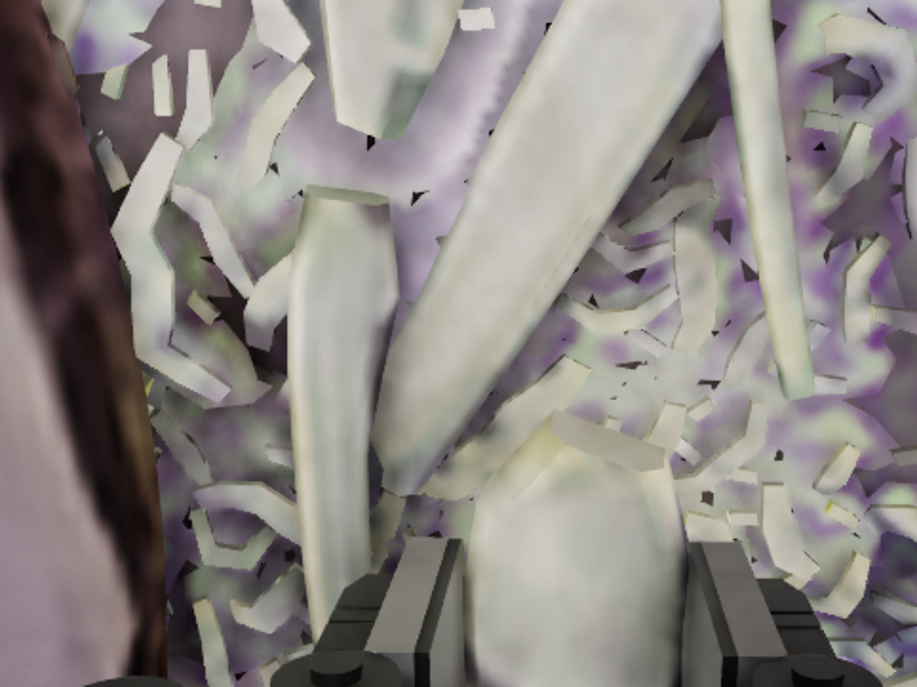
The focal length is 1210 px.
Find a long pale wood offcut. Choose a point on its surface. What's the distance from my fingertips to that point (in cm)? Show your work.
Where the fingertips would meet: at (574, 630), depth ~ 15.3 cm
Long pale wood offcut: at (470, 297), depth ~ 16.0 cm
Forward = object depth - fingertip depth = 16.0 - 15.3 = 0.7 cm
Right of the fingertips ~ -1.4 cm
Down from the fingertips ~ -4.3 cm
Straight-line distance = sqrt(forward**2 + right**2 + down**2) = sqrt(0.7**2 + (-1.4)**2 + (-4.3)**2) = 4.6 cm
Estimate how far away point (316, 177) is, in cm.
15.9
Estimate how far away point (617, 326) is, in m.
0.169
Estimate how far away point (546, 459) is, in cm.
14.5
